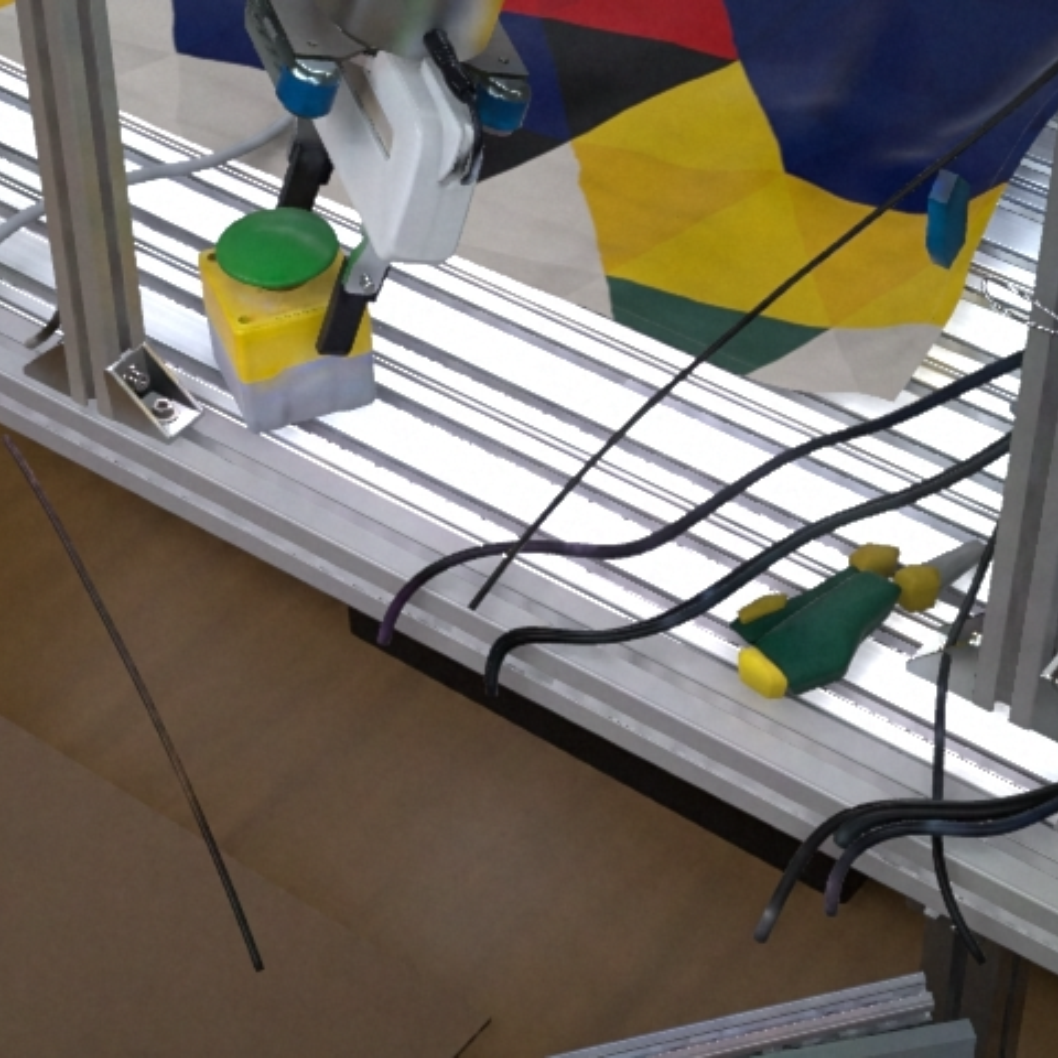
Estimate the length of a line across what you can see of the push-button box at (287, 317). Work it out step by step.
Physical span ≈ 10.8 cm
Edges: (260, 209), (314, 418)
Span in pixels = √((314 − 260)² + (418 − 209)²) = 216 px
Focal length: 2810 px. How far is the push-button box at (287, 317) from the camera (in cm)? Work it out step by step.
Depth = focal length × physical span / span in pixels = 2810 × 10.8 / 216 = 140.5 cm
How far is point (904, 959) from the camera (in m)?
2.076
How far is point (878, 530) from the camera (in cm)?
133.9
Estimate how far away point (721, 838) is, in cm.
216.1
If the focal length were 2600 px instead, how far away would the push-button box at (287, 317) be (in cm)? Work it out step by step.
Depth = focal length × physical span / span in pixels = 2600 × 10.8 / 216 = 130.0 cm
